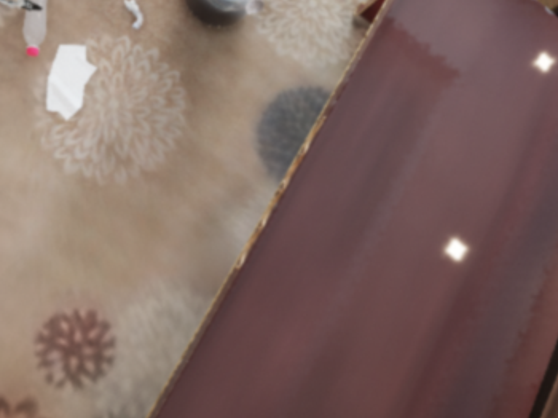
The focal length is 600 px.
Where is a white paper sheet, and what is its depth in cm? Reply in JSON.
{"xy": [64, 90], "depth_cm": 174.0}
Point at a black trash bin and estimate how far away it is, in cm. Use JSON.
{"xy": [201, 3], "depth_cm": 179.1}
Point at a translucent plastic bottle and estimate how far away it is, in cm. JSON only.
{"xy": [34, 34], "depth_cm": 168.7}
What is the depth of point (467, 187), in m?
1.543
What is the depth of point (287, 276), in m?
1.348
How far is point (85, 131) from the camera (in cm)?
174.7
